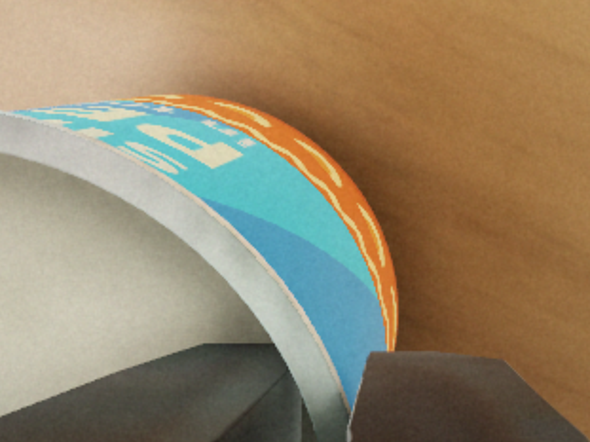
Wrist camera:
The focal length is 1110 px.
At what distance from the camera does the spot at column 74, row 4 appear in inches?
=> approximately 6.8 inches
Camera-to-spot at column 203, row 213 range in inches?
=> approximately 3.4 inches
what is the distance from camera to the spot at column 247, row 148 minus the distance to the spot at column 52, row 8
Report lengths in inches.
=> approximately -1.8 inches
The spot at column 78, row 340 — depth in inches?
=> approximately 3.9 inches
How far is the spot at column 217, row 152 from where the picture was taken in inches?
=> approximately 4.6 inches
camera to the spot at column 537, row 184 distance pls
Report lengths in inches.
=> approximately 6.6 inches
